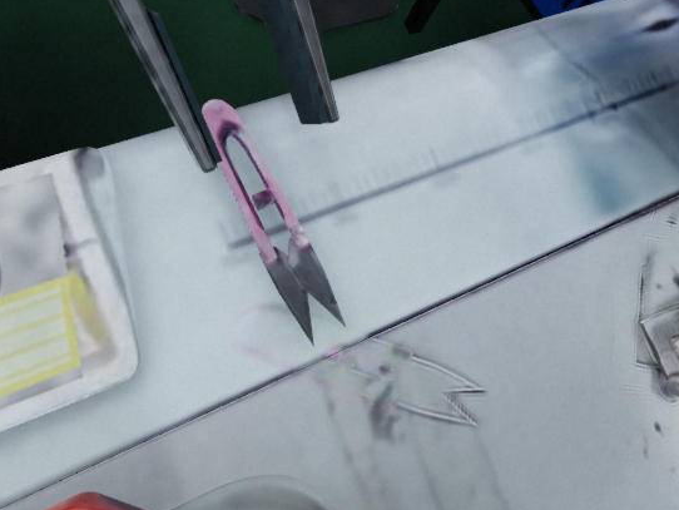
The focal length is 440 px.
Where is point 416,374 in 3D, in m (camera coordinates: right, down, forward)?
(0.033, 0.051, 0.188)

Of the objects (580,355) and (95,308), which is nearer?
(95,308)

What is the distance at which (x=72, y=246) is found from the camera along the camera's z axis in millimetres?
158

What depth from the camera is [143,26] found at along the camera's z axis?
0.384 ft

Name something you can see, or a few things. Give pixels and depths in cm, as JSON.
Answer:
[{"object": "pink thread snips", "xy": [306, 272], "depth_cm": 18.0}]

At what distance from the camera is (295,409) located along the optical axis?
176mm

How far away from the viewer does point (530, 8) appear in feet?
2.563

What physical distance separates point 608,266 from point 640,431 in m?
0.079

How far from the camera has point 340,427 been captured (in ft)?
0.584

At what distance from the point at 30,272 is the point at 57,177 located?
3.6cm

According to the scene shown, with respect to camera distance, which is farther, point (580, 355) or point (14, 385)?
point (580, 355)

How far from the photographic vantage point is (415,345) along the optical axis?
0.190 metres

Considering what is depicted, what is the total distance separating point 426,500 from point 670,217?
0.617ft

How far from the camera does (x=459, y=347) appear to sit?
19.4 cm

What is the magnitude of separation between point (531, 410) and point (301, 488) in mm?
106

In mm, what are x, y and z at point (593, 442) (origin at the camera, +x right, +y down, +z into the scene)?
(116, 86, 201)

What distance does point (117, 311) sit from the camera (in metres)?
0.158

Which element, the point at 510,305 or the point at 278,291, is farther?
the point at 510,305
